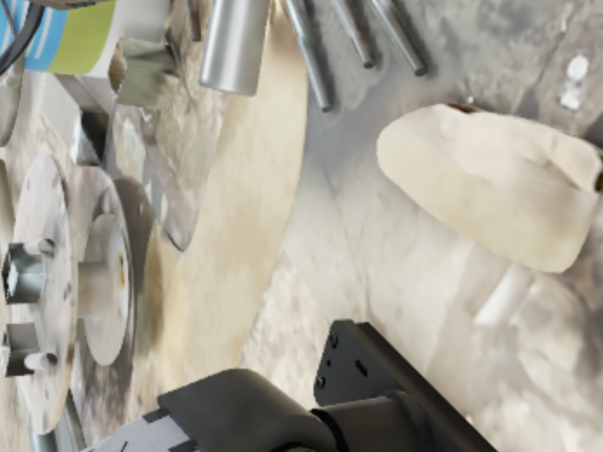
Comparing the round metal plate at 28,340 with the square tube offcut at 144,63, the nearer to the camera is the square tube offcut.
The metal pin at 406,47 sits 44.9 cm from the camera.
From the viewpoint of this photo, the beige slab at 456,149 is 39.2 cm away.
